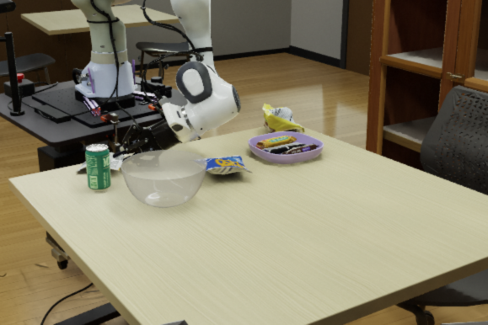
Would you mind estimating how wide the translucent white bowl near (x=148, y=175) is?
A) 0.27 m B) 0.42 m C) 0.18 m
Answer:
C)
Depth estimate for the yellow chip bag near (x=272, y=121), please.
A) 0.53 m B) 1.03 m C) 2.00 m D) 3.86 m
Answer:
C)
